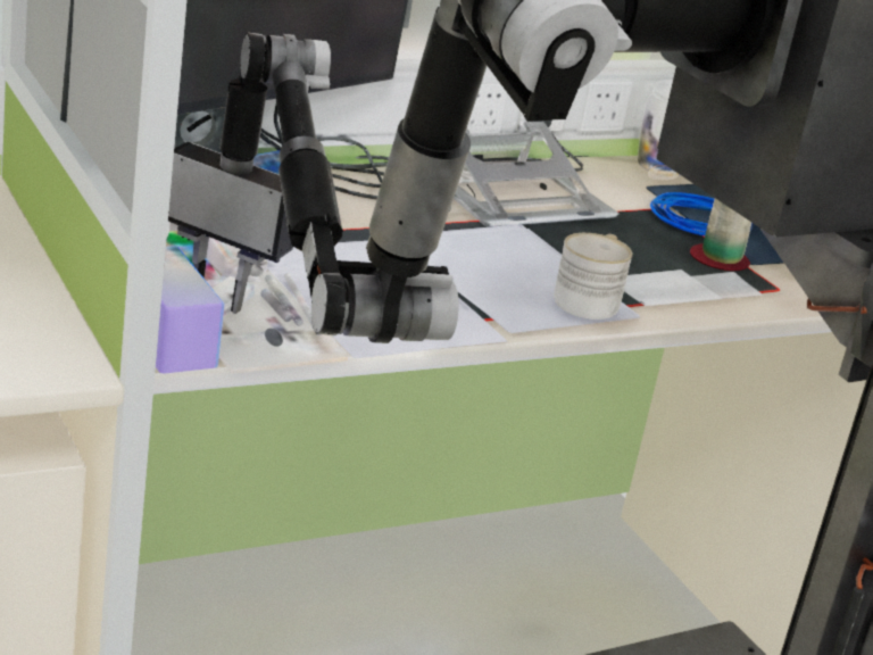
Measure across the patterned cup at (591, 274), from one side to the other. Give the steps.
Real size: about 8.5 cm
Edge pixels: (559, 268), (626, 282)
Size in pixels = sqrt((626 - 559)^2 + (282 - 268)^2) = 68 px
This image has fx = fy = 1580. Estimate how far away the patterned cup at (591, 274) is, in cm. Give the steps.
Distance from the camera = focal length * real size / size in pixels = 1580 * 8.5 / 68 = 197.5 cm
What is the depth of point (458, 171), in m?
1.391
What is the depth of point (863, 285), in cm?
139.8
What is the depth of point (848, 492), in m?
1.431
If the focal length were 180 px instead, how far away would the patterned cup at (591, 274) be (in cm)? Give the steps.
Distance from the camera = focal length * real size / size in pixels = 180 * 8.5 / 68 = 22.5 cm
